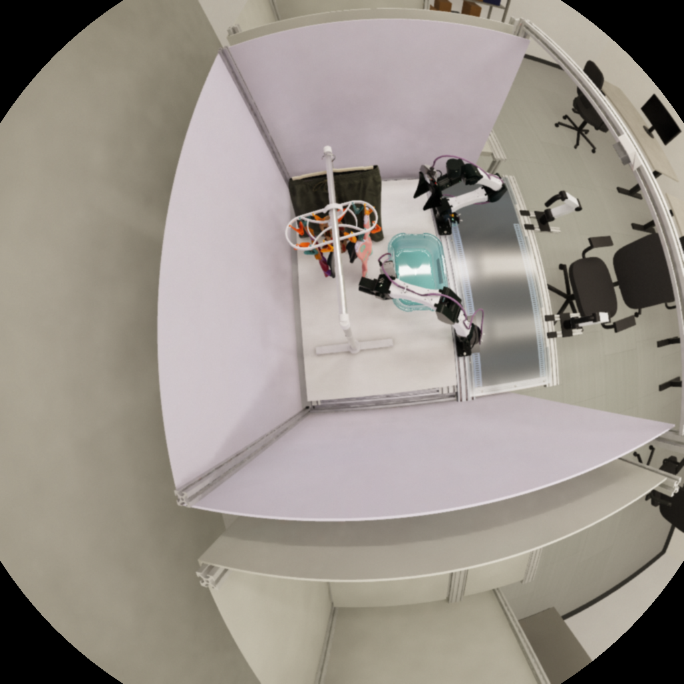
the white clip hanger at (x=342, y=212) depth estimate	76.0 cm
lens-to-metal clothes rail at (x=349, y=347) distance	127.2 cm
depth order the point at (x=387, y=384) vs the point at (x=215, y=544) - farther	The point at (x=387, y=384)
